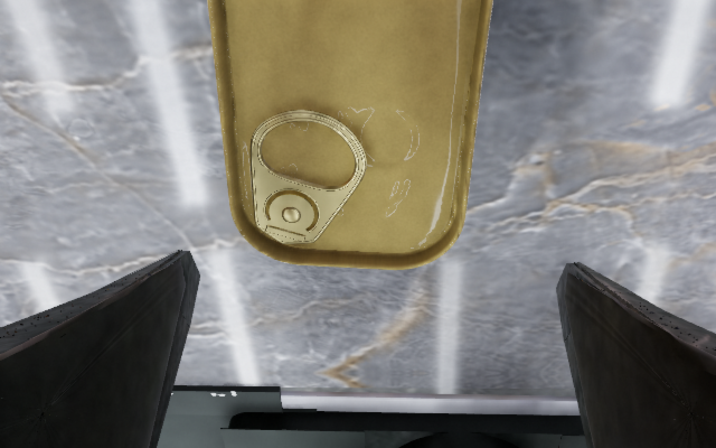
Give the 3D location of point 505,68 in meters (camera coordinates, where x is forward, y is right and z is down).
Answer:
(0.174, 0.041, -0.043)

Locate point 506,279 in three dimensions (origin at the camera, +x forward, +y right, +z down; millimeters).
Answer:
(220, 52, 20)

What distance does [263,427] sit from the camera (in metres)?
0.261

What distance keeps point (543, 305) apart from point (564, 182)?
2.09 inches

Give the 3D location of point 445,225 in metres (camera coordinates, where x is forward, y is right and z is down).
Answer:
(0.148, 0.021, 0.000)

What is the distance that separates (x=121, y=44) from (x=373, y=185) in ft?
0.288

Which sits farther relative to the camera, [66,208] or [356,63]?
[66,208]

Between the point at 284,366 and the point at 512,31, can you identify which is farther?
the point at 284,366

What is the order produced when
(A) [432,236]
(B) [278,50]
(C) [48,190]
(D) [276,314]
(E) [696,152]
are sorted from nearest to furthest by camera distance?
(B) [278,50] → (A) [432,236] → (E) [696,152] → (C) [48,190] → (D) [276,314]

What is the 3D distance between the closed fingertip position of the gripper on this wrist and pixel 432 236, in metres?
0.014

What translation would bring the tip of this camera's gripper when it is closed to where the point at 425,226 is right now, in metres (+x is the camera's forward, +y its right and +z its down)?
(0.004, 0.011, -0.005)

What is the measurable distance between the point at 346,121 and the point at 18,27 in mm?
106

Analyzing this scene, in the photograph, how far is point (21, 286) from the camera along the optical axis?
0.769ft

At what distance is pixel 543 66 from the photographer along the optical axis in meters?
0.173

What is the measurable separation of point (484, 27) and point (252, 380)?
0.189 m

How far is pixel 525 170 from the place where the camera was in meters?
0.193

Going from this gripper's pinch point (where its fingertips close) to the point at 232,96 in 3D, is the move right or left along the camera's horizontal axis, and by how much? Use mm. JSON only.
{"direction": "left", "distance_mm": 32}

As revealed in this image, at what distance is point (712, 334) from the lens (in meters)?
0.096

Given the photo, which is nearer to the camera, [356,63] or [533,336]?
[356,63]

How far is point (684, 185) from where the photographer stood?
0.194m

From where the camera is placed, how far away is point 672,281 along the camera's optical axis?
21.7 centimetres

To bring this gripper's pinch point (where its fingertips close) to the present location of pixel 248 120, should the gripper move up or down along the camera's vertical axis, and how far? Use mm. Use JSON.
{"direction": "up", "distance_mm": 28}

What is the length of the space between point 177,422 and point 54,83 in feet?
0.521

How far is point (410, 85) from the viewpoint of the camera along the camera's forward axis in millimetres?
128

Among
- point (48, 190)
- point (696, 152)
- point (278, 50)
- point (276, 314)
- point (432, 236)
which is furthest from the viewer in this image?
point (276, 314)

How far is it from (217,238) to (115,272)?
0.044 m

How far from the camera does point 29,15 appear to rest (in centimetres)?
17.2
